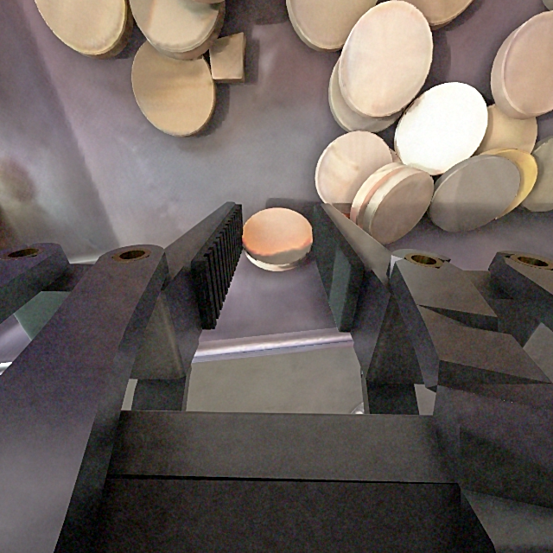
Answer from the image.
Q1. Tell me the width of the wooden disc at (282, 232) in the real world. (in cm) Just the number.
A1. 3.3

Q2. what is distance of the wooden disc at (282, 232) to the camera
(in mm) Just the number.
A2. 112

